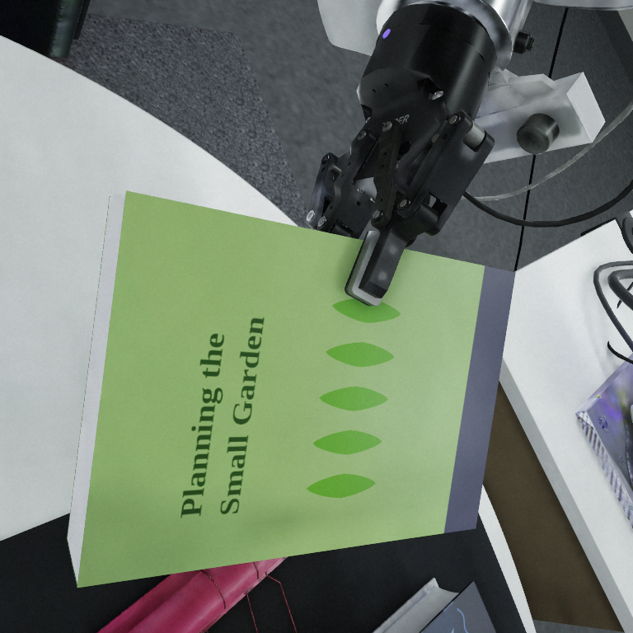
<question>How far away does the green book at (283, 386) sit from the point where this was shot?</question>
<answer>28.3 cm</answer>
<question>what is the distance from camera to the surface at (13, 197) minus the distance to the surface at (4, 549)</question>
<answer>6.9 cm</answer>
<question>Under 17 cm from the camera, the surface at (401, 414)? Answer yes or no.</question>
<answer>no</answer>
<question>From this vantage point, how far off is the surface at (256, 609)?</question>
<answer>38.5 cm</answer>
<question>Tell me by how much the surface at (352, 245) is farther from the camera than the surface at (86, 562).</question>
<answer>5.3 cm</answer>
